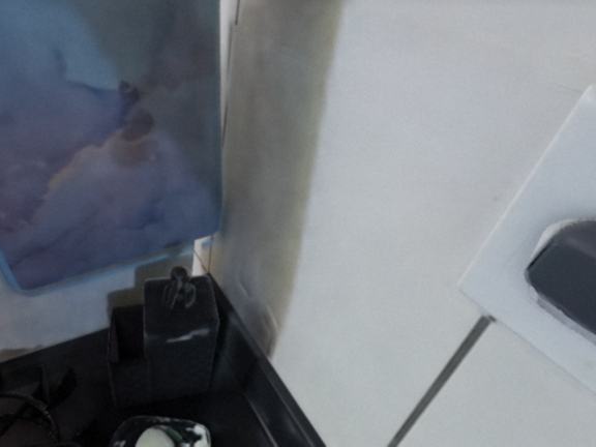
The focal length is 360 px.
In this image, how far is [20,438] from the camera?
0.34m

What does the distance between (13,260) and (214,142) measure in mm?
219

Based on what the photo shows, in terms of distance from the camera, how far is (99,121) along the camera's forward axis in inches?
11.58

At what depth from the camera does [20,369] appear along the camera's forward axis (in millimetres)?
377

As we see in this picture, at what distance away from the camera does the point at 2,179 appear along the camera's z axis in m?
0.28

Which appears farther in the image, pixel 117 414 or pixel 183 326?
pixel 117 414

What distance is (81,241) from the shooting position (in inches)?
13.54

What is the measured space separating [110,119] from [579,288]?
0.33 meters

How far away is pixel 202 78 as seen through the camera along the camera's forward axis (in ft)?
1.06

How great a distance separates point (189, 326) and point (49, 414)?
5.95 inches

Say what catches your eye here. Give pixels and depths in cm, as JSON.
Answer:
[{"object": "black sponge caddy", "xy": [183, 344], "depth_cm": 35.0}, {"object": "black dish", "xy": [137, 426], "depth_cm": 35.9}]

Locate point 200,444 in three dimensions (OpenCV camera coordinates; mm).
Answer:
(-103, 228, 362)

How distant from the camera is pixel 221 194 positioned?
0.41m

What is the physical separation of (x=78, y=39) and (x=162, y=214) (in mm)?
179

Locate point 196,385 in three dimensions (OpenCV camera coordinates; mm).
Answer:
(-119, 186, 402)

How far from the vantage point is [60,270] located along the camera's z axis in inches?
13.68

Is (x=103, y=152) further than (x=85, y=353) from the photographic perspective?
No

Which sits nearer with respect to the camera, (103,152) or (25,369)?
(103,152)
